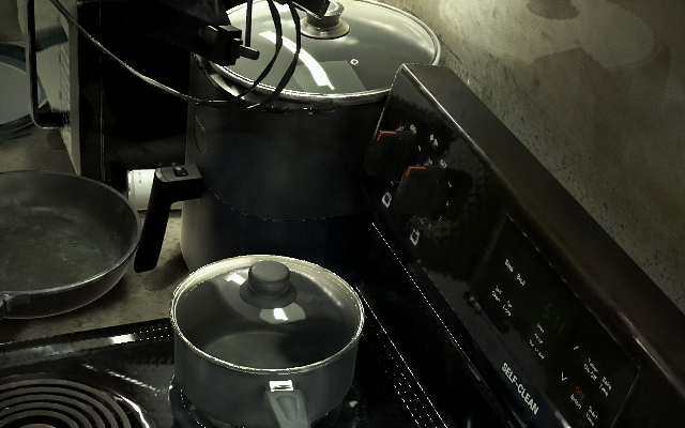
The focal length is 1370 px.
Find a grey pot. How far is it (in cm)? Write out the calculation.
Location: (283, 393)
Edges: (176, 379), (352, 379)
Span in the image = 352 - 176 = 176 px
Actual span ≈ 17.3 cm
Depth = focal length × actual span / span in the image = 1370 × 17.3 / 176 = 134.7 cm
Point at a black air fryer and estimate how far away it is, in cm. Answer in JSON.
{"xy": [206, 243], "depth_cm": 157.3}
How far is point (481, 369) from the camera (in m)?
1.31
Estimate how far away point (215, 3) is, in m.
1.31
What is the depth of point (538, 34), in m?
1.36
